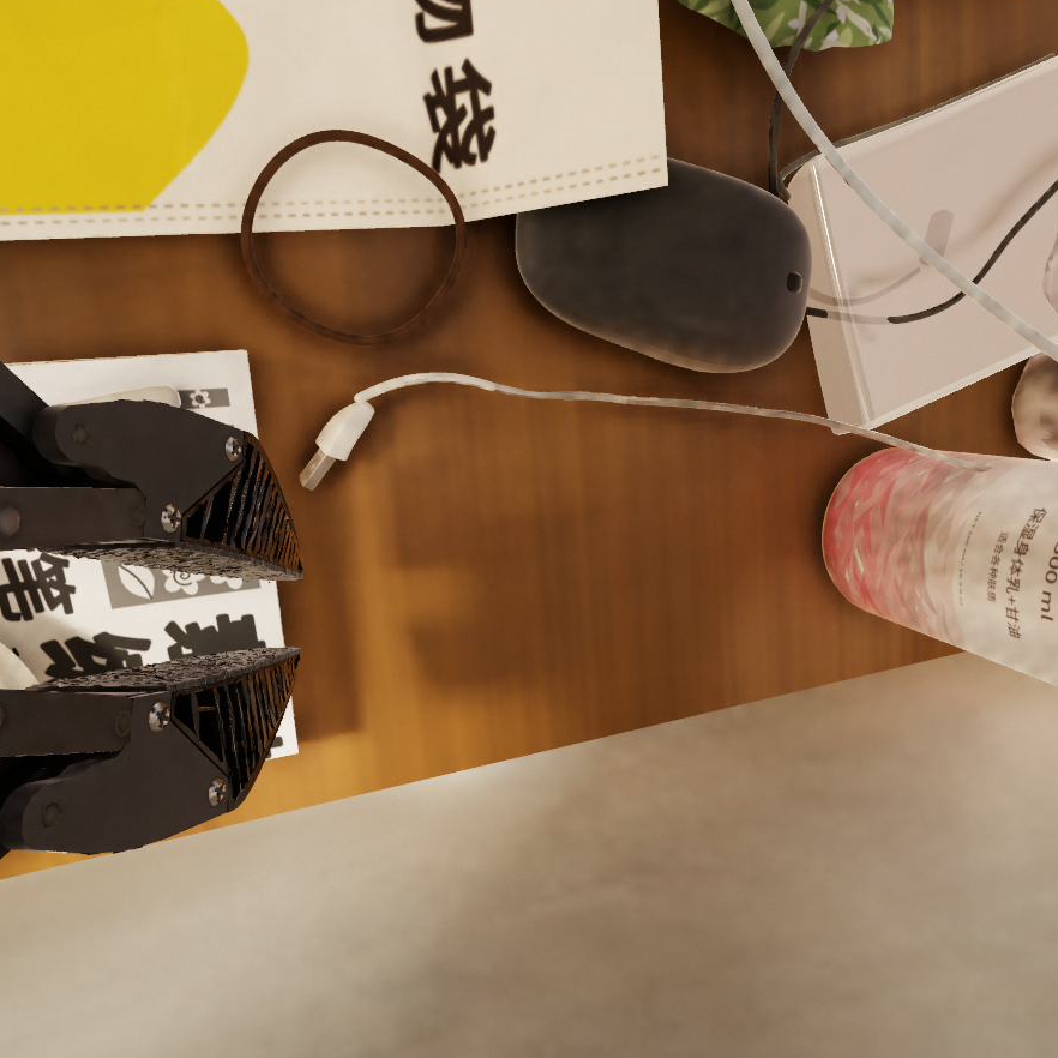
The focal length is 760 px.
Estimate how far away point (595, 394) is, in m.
0.263
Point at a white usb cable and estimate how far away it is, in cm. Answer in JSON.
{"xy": [346, 419], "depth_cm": 22.8}
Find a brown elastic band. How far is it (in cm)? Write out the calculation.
Location: (272, 299)
Edge pixels: (306, 328), (397, 146)
Apparent size = √((397 - 306)² + (328 - 146)²) = 203 px
True size ≈ 5.9 cm
Depth = focal length · true size / apparent size = 760 · 5.9 / 203 = 22.1 cm
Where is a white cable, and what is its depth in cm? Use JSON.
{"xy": [767, 58], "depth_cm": 23.1}
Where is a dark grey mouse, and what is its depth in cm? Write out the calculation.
Location: (732, 258)
Edge pixels: (523, 211), (807, 305)
Apparent size = √((807 - 523)² + (305 - 211)²) = 299 px
True size ≈ 10.1 cm
Depth = focal length · true size / apparent size = 760 · 10.1 / 299 = 25.7 cm
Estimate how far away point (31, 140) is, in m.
0.205
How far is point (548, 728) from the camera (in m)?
0.277
